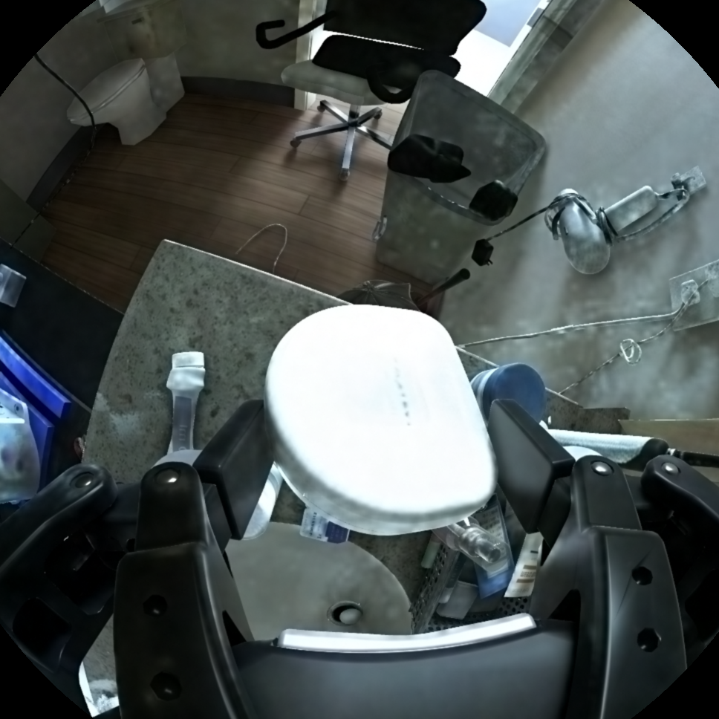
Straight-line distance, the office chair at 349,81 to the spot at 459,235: seven hundred thirty-five millimetres.
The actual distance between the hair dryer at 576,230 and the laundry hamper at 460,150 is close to four hundred nine millimetres.
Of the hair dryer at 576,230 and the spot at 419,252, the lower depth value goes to the hair dryer at 576,230.
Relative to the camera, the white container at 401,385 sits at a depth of eighty-nine millimetres.
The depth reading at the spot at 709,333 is one hundred sixty-seven millimetres.
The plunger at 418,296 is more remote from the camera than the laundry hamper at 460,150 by five hundred sixty-nine millimetres.
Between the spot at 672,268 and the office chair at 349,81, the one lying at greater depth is the office chair at 349,81.
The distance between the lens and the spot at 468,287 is nine hundred twenty-eight millimetres.
